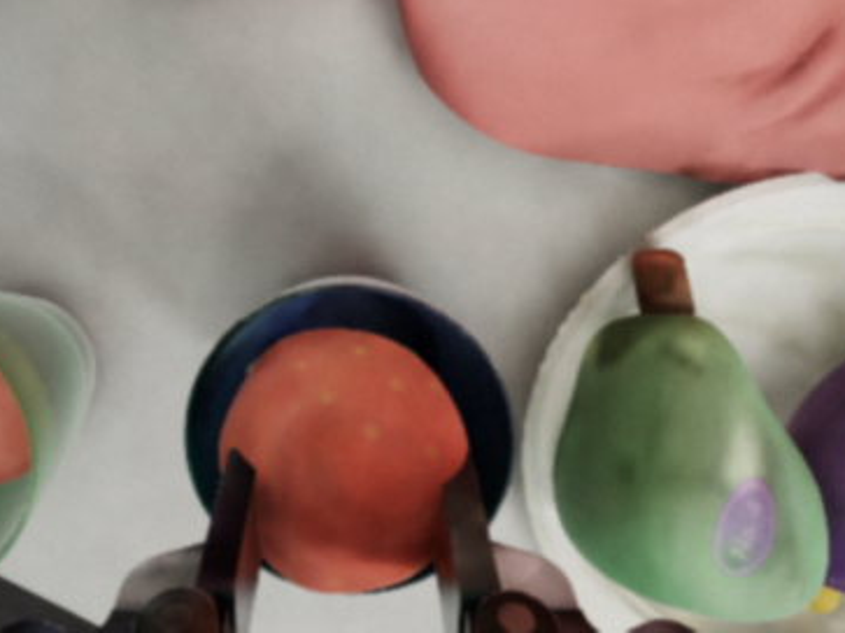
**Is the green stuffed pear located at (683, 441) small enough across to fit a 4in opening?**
Yes.

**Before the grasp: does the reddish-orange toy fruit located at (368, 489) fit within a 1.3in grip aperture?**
No.

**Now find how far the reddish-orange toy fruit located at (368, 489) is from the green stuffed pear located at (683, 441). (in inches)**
Around 3.8in.

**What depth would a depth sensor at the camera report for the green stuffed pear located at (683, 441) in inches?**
Its depth is about 7.3in.

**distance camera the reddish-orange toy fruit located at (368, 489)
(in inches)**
Its depth is about 5.2in.

